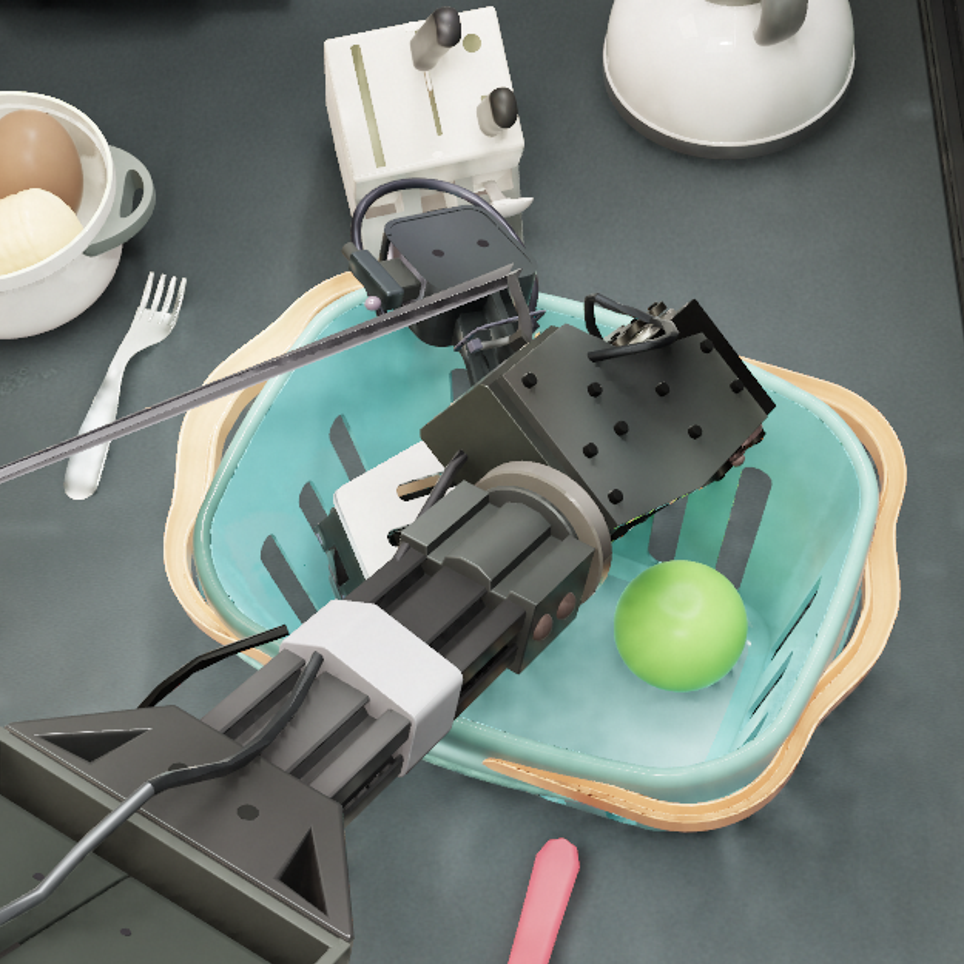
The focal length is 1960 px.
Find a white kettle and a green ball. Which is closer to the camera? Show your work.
White kettle: at (773, 90), depth ≈ 94.5 cm
Green ball: at (665, 643), depth ≈ 79.6 cm
Comparison: 79.6 < 94.5
Closer: green ball
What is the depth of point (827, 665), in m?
0.705
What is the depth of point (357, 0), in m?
1.047
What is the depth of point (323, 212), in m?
0.977
